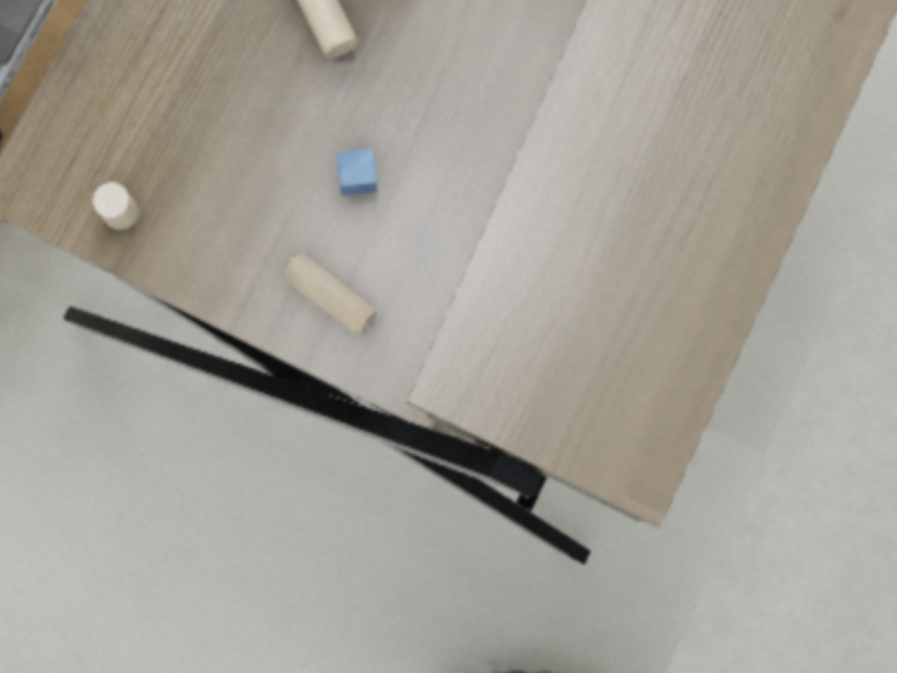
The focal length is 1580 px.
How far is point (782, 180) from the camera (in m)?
1.141
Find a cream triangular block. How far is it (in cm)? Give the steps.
Location: (341, 310)
Edge pixels: (288, 262), (368, 323)
Span in pixels = √((368 − 288)² + (323 − 262)²) = 101 px
True span ≈ 8.2 cm
Distance = focal length × true span ÷ span in pixels = 1580 × 8.2 ÷ 101 = 128.3 cm
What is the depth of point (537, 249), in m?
1.147
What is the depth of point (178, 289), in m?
1.308
